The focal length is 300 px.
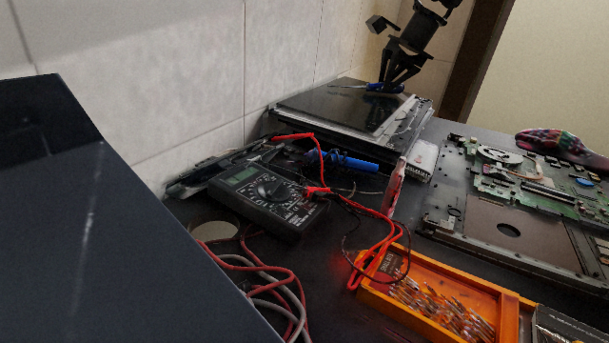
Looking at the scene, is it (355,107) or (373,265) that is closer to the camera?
(373,265)

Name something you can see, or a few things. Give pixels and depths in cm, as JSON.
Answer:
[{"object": "black digital multimeter", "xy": [265, 192], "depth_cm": 34.1}, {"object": "blue handled screwdriver", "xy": [378, 86], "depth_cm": 65.5}]

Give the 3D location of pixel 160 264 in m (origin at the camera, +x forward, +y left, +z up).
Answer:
(0.157, 0.075, -0.048)

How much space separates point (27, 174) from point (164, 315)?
94 mm

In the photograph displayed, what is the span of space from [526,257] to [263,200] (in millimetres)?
288

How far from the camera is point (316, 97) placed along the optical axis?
1.947 feet

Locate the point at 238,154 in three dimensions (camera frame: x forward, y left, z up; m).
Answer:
(0.418, 0.091, 0.023)

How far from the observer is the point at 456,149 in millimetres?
579

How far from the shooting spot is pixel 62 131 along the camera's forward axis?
16.3 cm

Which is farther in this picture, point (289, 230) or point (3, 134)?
point (289, 230)

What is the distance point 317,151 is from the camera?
0.44 m

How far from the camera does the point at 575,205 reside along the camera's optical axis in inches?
16.88

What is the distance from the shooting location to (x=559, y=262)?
13.05 inches

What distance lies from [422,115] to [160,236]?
552 mm

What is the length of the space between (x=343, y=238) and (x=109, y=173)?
23.2 cm

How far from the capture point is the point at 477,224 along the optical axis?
380mm

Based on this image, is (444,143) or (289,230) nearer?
(289,230)

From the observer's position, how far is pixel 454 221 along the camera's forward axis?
36.6 centimetres
